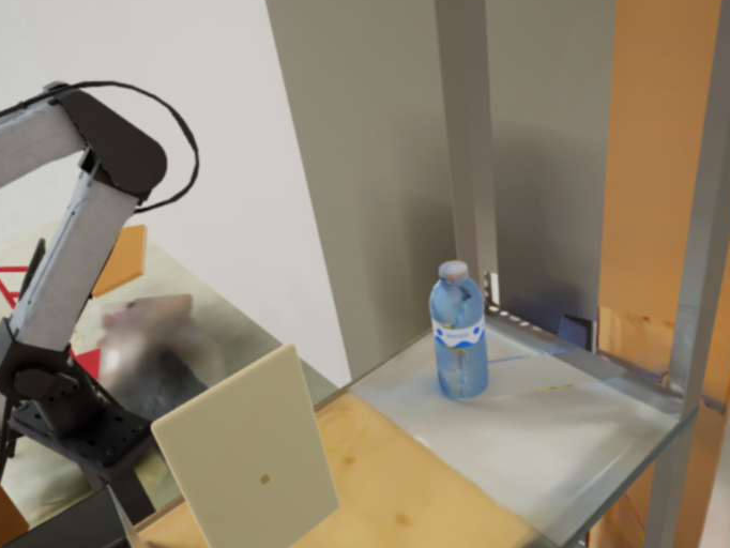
Prompt: Estimate the real-world distance between the blue water bottle at pixel (x=466, y=347) and the beige rectangular panel at pixel (x=259, y=460).
(A) 0.413 m
(B) 0.788 m
(C) 0.217 m
(D) 1.501 m
Response: A

Prompt: Let me know whether the blue water bottle at pixel (x=466, y=347) is farther from the camera than 0.4 m.
(A) No
(B) Yes
Response: B

Prompt: Can you tell me which is farther away, point (x=27, y=115) or point (x=279, y=499)?
(A) point (x=279, y=499)
(B) point (x=27, y=115)
Response: B

Prompt: Which object lies further away from the lens, point (x=534, y=389) or the beige rectangular panel at pixel (x=259, y=460)?
(A) the beige rectangular panel at pixel (x=259, y=460)
(B) point (x=534, y=389)
Response: B

Prompt: Estimate, in the real 3D scene, the distance from point (x=454, y=334) to point (x=279, y=499).
(A) 0.384 m
(B) 0.799 m
Response: A

